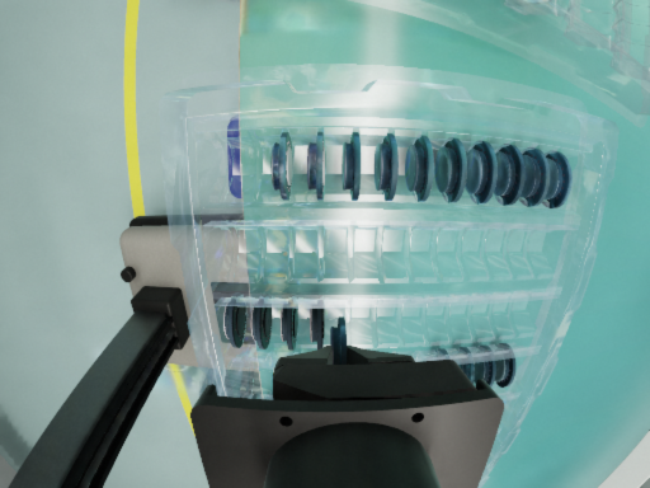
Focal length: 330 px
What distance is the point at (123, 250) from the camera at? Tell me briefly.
Looks like 799 mm.

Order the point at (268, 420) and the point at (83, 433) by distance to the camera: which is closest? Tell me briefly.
The point at (268, 420), I think.

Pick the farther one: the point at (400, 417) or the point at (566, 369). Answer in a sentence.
I think the point at (566, 369).

